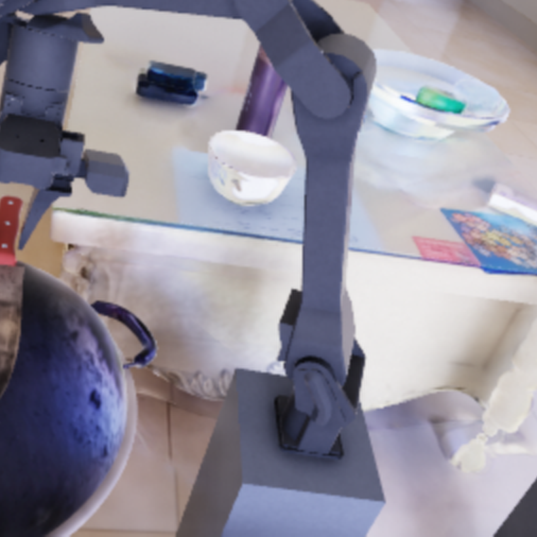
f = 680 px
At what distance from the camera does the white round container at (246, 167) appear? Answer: Depth: 1018mm.
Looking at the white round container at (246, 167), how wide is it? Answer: 127mm wide.
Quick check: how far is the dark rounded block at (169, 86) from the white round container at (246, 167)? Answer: I'd say 253mm.
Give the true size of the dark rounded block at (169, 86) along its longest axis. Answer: 125mm.
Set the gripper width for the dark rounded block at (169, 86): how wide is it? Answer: roughly 72mm
